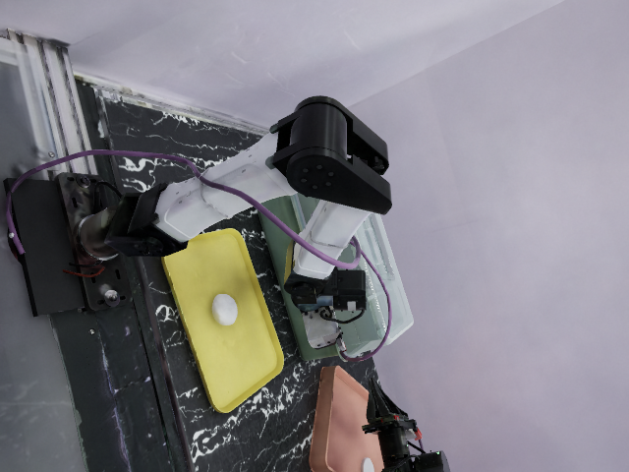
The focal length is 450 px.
- Find the depth of the yellow tray at <211, 264>. [cm]
- 85.1 centimetres
- Using depth, how far is the white dough ball at <219, 307> from the yellow tray at <211, 264> in cm?
- 9.1 centimetres
- Could you estimate how far the white dough ball at <219, 307> is from the camera in cm?
- 80.5 centimetres
- So how far away from us is point <243, 339> in this picture in cm?
- 86.1 centimetres
- How much distance separates the camera from point <118, 449> in cm?
- 59.8 centimetres
